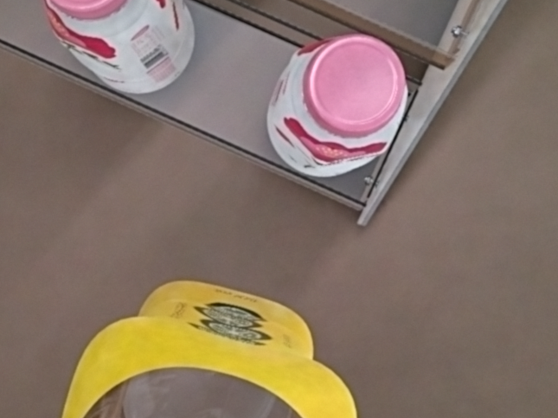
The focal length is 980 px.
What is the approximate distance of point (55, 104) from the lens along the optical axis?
1.943 feet

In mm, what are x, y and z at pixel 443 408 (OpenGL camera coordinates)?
(99, -121, -600)

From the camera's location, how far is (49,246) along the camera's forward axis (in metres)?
0.594

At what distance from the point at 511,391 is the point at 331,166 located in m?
0.199

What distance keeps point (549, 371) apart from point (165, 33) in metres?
0.312

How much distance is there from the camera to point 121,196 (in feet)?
1.949

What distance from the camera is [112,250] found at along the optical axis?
23.40 inches

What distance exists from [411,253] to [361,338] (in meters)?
0.060

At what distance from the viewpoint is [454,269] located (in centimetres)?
59.9

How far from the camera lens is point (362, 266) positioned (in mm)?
598

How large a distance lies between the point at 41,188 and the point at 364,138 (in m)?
0.248

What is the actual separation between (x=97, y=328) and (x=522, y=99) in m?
0.292

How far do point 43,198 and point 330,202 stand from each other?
17.5 centimetres

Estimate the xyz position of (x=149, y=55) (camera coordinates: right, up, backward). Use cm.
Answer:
(-6.5, 7.7, -49.0)

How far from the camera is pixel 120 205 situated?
594mm

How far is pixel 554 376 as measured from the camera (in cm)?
60.1

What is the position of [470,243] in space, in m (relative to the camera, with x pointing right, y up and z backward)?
(0.115, -0.021, -0.599)

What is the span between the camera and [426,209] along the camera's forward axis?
1.962ft
